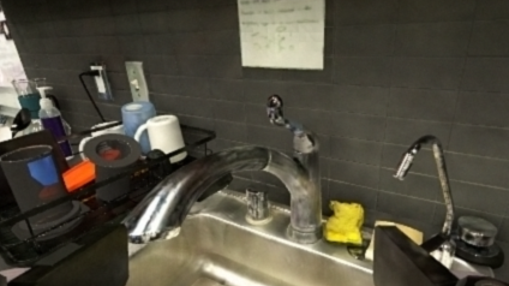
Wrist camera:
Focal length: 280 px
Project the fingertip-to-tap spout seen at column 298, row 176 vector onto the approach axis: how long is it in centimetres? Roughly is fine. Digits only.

31

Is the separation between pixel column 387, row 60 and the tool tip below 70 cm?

Yes.

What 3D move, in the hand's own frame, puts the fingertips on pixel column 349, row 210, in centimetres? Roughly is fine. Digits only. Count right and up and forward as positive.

(14, -12, 40)

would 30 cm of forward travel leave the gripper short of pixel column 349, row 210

Yes.

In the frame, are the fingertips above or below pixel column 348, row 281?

Above.

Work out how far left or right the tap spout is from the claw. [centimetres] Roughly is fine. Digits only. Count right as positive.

4

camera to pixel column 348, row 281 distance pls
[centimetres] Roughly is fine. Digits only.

44

